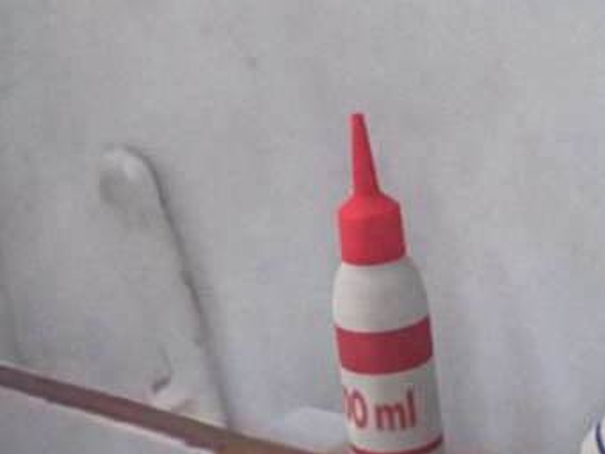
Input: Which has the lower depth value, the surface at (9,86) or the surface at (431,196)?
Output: the surface at (431,196)
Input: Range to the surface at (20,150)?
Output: 81.6 cm
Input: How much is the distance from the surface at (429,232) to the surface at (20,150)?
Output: 26.9 cm
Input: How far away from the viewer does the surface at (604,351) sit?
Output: 60.1 cm
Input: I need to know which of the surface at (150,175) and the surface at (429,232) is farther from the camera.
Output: the surface at (150,175)
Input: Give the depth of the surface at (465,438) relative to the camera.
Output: 66.3 cm
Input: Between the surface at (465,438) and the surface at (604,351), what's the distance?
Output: 8.8 cm
